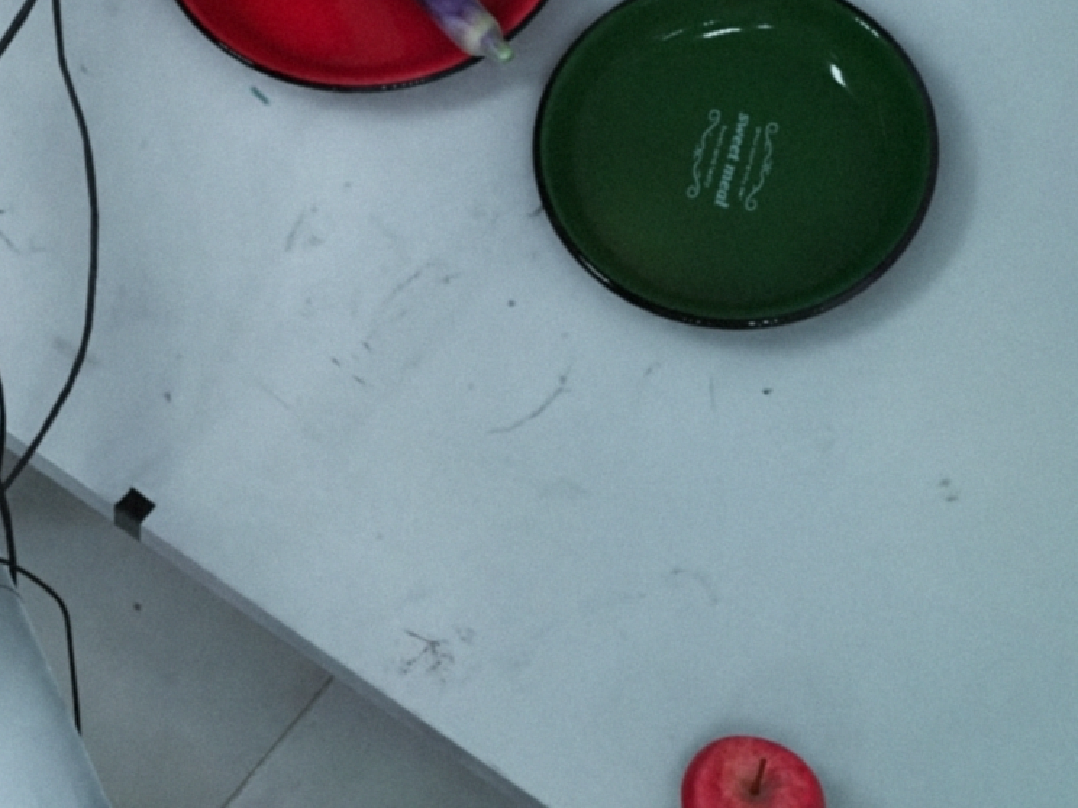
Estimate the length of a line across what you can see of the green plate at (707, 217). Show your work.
Physical span: about 22.4 cm
Edges: (532, 151), (938, 151)
Span in pixels = 938 - 532 = 406 px
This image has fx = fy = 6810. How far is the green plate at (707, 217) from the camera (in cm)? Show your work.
Distance = focal length * physical span / span in pixels = 6810 * 22.4 / 406 = 375.7 cm
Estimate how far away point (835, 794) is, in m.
3.611
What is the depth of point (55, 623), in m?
4.287
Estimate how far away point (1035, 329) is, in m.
3.738
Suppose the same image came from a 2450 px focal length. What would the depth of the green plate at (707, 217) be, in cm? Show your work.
Distance = focal length * physical span / span in pixels = 2450 * 22.4 / 406 = 135.2 cm
